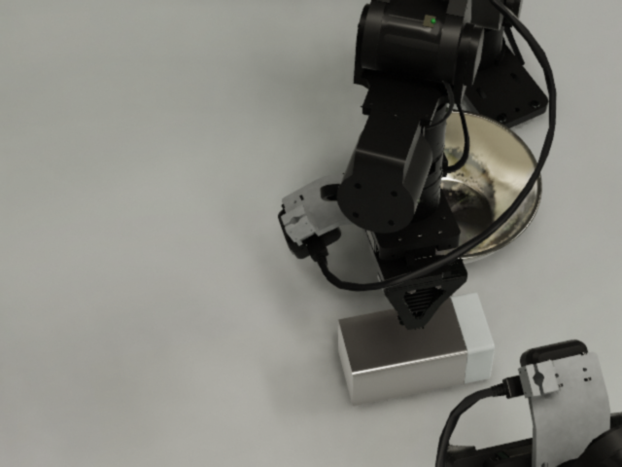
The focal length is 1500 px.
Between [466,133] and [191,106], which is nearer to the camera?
[466,133]

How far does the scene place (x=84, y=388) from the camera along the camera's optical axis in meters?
1.339

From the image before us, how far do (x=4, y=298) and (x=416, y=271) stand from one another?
1.531 feet

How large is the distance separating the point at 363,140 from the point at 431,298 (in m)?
0.201

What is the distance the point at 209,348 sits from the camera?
1.359 metres

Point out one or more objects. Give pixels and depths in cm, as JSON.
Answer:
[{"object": "rectangular box", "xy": [468, 325], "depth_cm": 129.6}]

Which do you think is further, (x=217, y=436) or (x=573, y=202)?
(x=573, y=202)

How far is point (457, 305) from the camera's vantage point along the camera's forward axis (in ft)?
4.292

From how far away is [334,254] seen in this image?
141.3 centimetres

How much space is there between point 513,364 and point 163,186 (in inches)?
15.10

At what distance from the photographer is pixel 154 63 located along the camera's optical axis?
5.088ft

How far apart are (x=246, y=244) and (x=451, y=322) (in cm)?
23.0

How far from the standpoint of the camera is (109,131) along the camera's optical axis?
150.2 centimetres

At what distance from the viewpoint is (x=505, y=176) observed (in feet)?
4.693

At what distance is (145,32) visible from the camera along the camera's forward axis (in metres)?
1.575

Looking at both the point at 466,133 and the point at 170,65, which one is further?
the point at 170,65

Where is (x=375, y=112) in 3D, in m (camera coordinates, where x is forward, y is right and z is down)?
(1.056, 0.046, -0.085)

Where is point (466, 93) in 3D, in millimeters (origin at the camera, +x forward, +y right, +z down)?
(1490, 155, -139)
